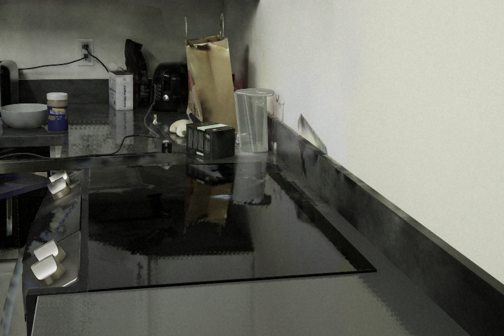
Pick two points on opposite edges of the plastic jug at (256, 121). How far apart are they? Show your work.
Real span ≈ 9.4 cm
Opposite edges: (237, 122), (267, 121)
Span in pixels = √((267 - 237)² + (122 - 121)²) = 30 px
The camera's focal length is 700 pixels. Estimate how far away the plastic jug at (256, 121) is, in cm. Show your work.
Distance = focal length × real span / span in pixels = 700 × 9.4 / 30 = 219.3 cm
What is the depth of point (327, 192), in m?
1.675
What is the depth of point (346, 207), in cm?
155.3
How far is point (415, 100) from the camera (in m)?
1.260
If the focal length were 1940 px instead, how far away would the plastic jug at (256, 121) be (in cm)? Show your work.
Distance = focal length × real span / span in pixels = 1940 × 9.4 / 30 = 607.9 cm
